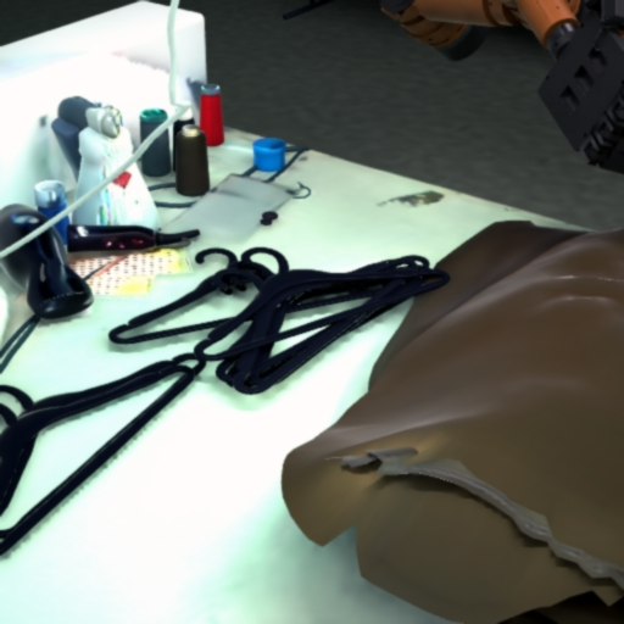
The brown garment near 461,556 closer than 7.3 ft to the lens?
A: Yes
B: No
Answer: A: Yes
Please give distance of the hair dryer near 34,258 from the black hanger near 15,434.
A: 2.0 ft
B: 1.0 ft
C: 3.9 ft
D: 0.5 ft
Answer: B: 1.0 ft
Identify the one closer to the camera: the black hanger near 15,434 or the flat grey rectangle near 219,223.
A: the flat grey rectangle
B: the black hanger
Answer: B: the black hanger
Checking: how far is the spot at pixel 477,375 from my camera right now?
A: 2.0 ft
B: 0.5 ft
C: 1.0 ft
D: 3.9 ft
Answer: D: 3.9 ft
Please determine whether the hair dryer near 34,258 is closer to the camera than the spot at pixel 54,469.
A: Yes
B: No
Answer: B: No
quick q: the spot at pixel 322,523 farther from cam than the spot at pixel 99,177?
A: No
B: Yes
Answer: A: No
